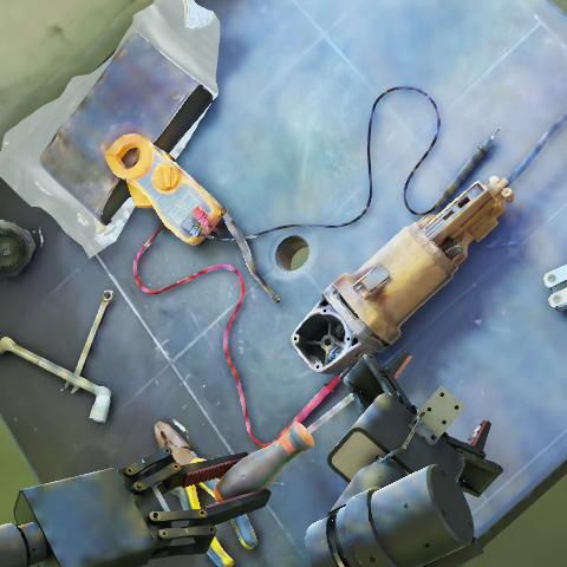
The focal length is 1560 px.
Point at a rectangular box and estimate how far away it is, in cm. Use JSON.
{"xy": [145, 79], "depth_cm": 178.5}
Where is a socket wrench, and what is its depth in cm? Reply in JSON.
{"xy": [8, 344], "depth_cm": 179.8}
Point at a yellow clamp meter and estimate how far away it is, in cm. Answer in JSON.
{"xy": [165, 183], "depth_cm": 173.4}
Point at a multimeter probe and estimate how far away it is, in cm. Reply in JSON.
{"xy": [468, 168], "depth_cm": 163.4}
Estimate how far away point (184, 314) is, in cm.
173.0
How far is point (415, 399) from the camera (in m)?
1.59
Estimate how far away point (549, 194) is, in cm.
159.8
